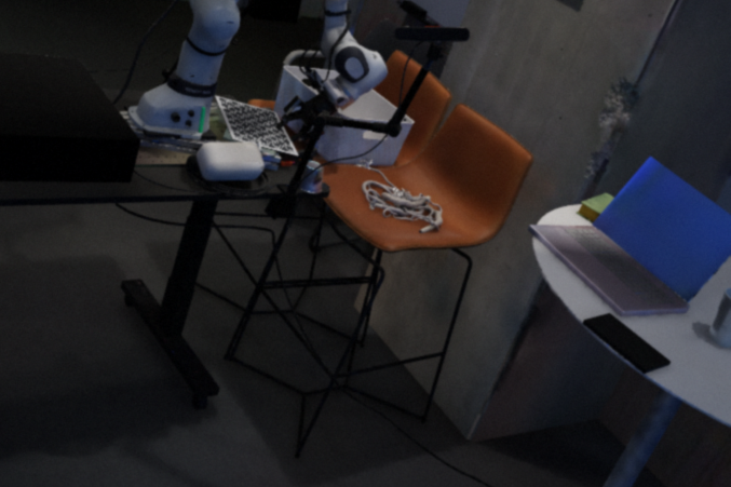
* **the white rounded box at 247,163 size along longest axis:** 20 cm
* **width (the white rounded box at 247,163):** 10 cm
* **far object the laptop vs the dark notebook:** the laptop
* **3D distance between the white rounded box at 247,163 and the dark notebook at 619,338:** 105 cm
